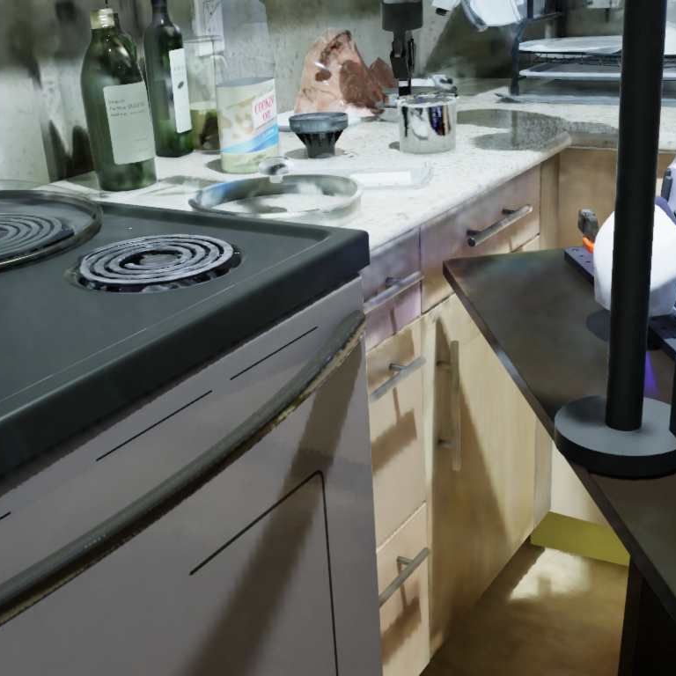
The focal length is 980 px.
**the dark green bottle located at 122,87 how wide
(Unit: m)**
Approximately 0.09 m.

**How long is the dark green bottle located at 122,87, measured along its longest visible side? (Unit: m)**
Approximately 0.25 m.

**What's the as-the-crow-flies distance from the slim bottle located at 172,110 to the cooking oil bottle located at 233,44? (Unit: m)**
Approximately 0.24 m.

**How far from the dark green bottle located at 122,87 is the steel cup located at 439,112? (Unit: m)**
Approximately 0.48 m.

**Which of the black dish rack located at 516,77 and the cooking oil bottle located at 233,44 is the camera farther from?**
The black dish rack.

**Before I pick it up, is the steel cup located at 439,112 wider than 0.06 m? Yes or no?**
Yes.

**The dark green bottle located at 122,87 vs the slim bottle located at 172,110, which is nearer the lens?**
The dark green bottle.

